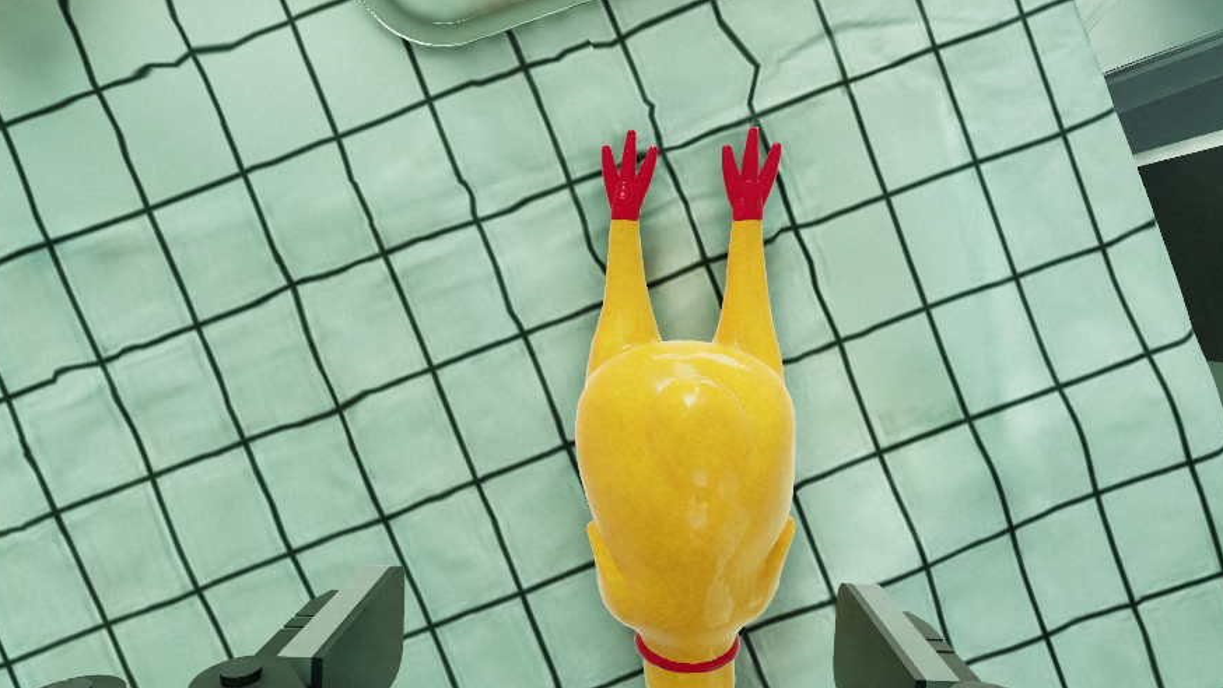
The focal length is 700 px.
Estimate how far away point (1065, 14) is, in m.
0.28
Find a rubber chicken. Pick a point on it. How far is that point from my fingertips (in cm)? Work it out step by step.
Where the fingertips would meet: at (621, 608), depth ≈ 14.5 cm
Rubber chicken: at (656, 548), depth ≈ 22.0 cm
Forward = object depth - fingertip depth = 22.0 - 14.5 = 7.5 cm
Right of the fingertips ≈ 1.0 cm
Down from the fingertips ≈ 1.1 cm
Distance = √(forward² + right² + down²) = √(7.5² + 1.0² + 1.1²) = 7.6 cm
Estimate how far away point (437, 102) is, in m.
0.27
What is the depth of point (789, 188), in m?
0.28
